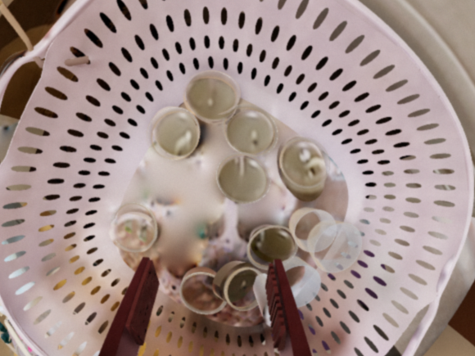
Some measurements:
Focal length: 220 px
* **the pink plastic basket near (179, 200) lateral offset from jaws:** 3.3 cm to the left
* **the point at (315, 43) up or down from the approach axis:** up
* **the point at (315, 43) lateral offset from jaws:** 6.8 cm to the right
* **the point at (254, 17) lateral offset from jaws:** 2.7 cm to the right
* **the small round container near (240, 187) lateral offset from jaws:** 1.9 cm to the right
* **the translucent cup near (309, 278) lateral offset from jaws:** 8.8 cm to the right
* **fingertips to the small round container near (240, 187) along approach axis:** 7.8 cm
